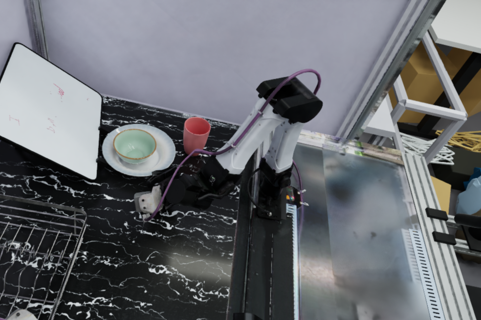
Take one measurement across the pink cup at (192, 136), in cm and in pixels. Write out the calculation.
Real span: about 7.4 cm
Edges: (183, 136), (208, 136)
Span in the image = 208 - 183 = 25 px
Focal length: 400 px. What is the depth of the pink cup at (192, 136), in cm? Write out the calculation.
Distance = focal length * real span / span in the image = 400 * 7.4 / 25 = 118.4 cm
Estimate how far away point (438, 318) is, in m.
1.022
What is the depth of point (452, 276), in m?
1.114
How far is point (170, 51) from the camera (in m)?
1.266
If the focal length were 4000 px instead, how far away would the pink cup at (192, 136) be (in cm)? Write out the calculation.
Distance = focal length * real span / span in the image = 4000 * 7.4 / 25 = 1184.0 cm
